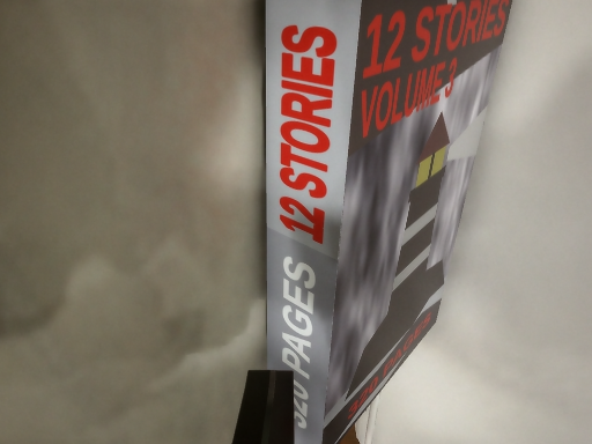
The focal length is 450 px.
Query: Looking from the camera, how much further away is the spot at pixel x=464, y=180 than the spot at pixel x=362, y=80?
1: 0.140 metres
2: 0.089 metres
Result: 2
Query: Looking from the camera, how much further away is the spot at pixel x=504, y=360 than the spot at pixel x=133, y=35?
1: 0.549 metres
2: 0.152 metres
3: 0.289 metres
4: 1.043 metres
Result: 2
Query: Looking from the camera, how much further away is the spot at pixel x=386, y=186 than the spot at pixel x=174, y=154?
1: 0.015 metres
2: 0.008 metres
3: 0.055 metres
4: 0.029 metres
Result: 4
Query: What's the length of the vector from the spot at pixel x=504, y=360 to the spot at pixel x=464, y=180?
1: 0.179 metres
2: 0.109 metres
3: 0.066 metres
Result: 2
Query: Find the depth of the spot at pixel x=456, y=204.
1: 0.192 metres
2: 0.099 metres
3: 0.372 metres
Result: 1
